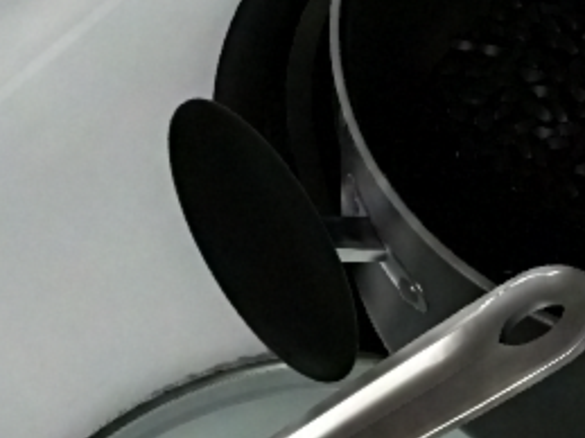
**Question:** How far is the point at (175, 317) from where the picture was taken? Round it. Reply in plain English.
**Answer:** I'd estimate 95 cm.

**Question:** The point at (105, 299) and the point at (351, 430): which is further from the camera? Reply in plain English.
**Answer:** The point at (105, 299), by depth.

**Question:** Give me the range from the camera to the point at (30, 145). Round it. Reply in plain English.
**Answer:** Looks like 99 cm.

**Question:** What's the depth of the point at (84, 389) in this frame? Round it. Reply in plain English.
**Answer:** It's roughly 93 cm from the lens.

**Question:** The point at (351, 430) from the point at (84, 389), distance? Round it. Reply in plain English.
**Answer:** 16 cm

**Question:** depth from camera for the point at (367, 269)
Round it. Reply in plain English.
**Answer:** Looks like 88 cm.

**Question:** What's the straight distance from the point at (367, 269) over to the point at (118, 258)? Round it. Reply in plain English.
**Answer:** Around 11 cm, point to point.

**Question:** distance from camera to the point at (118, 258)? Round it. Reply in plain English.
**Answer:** Looks like 96 cm.

